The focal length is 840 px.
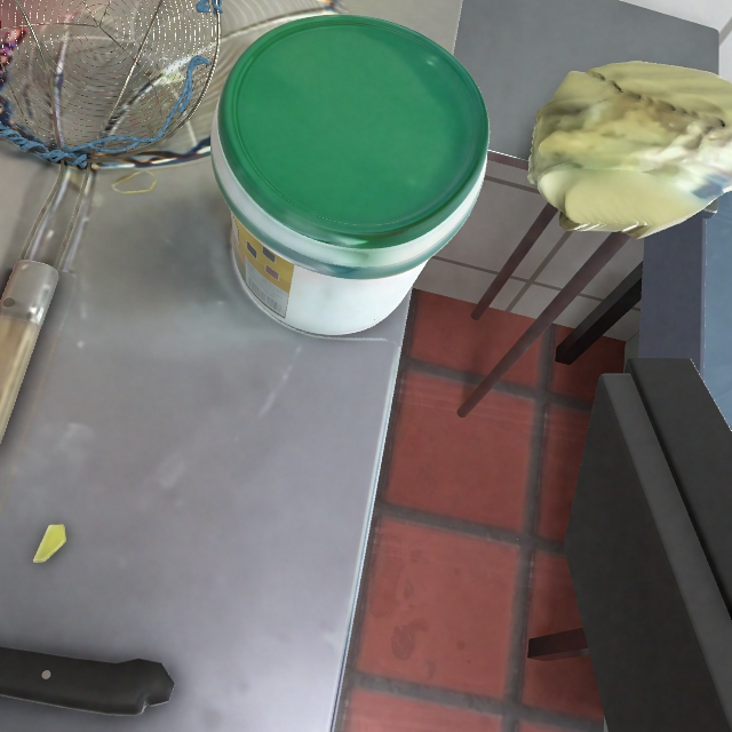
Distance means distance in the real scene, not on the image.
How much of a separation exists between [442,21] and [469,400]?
0.844m

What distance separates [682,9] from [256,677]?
84.0 centimetres

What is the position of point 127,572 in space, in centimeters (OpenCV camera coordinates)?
(-13.7, 11.8, 48.3)

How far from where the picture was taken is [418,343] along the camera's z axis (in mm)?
1555

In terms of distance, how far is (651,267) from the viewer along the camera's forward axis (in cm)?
116.3

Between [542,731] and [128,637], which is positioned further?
[542,731]

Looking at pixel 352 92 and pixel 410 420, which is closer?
pixel 352 92

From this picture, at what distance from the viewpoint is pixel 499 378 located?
1.335m

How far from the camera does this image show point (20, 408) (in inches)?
19.94

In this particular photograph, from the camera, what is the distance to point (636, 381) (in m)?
0.084

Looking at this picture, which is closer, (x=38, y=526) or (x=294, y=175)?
(x=294, y=175)

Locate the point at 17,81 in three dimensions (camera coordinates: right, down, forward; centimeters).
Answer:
(-24.4, -19.9, 59.1)

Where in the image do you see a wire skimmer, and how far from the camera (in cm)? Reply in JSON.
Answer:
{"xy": [32, 308], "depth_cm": 51.5}

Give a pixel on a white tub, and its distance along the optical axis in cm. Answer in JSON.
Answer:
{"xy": [280, 275], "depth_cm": 49.8}

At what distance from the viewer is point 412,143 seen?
45.9cm

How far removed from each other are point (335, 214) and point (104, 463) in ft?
0.682

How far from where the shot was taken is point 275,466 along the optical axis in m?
0.522

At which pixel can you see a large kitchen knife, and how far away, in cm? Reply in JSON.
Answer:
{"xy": [98, 687], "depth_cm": 44.1}

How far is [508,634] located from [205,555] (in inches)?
39.59

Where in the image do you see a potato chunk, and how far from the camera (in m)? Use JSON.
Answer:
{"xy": [55, 535], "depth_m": 0.478}

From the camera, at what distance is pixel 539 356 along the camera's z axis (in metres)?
1.593
